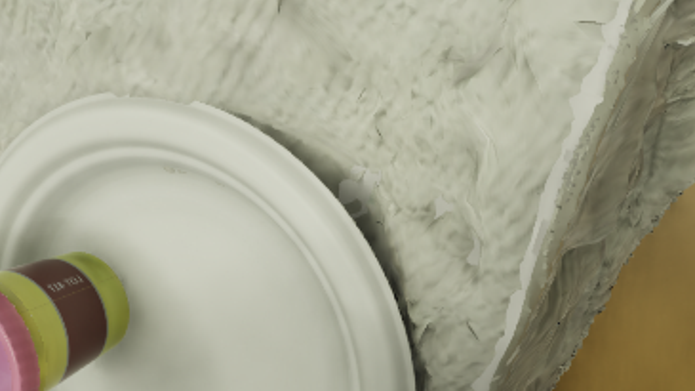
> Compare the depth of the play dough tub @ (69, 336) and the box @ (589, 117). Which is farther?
the play dough tub
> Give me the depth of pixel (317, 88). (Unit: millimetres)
193 mm
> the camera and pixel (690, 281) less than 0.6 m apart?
yes
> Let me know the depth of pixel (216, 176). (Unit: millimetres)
202 mm
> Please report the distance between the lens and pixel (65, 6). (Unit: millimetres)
207 mm
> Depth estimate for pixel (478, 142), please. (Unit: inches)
6.9 in
